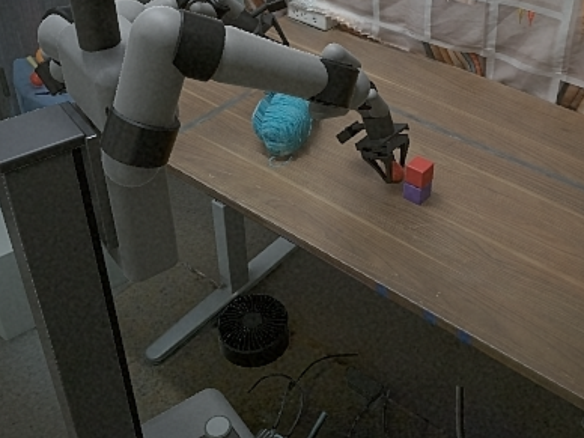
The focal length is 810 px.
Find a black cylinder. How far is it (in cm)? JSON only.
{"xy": [264, 324], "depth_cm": 235.8}
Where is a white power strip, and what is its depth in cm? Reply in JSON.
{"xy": [321, 24], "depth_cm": 220.9}
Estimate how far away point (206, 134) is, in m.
1.792
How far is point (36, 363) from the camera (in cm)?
232.7
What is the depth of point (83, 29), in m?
1.145
